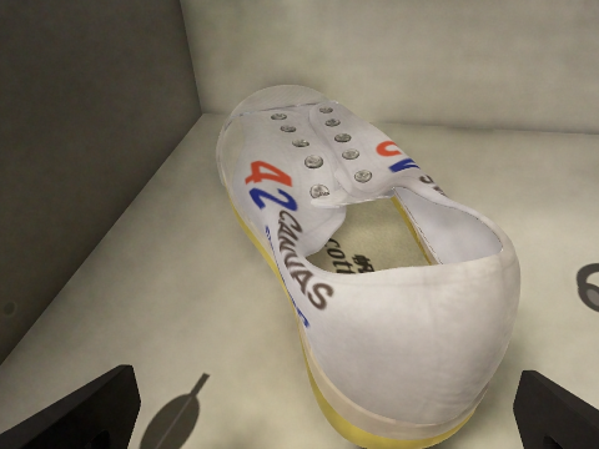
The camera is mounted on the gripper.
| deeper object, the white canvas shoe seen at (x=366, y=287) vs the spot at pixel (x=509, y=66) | the spot at pixel (x=509, y=66) |
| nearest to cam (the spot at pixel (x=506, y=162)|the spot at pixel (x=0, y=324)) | the spot at pixel (x=0, y=324) |
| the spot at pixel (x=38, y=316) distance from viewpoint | 7.6 in |
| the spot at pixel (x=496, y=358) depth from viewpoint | 4.2 in |
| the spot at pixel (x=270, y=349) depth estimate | 6.7 in |
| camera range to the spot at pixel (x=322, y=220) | 7.4 in |
